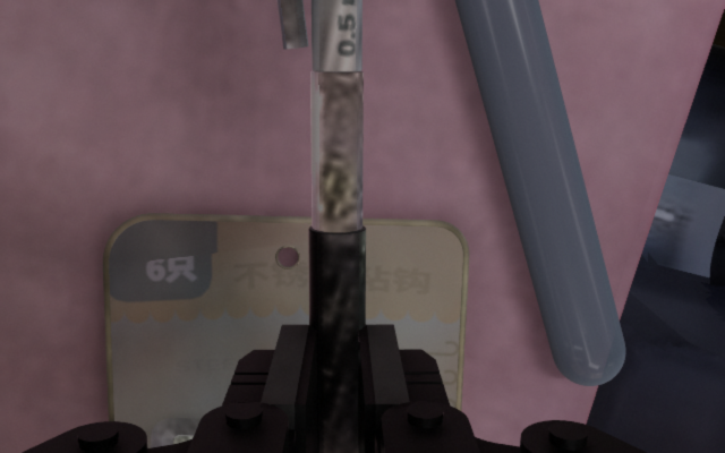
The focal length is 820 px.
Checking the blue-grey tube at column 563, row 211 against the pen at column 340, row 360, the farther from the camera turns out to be the blue-grey tube.
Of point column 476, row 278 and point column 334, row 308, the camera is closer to point column 334, row 308.
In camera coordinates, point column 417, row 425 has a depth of 0.110m.
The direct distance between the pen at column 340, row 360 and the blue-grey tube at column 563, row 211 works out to 0.087m.
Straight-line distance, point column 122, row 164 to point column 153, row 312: 0.042m.
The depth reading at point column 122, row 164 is 0.224m.
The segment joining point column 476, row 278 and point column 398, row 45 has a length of 0.068m.
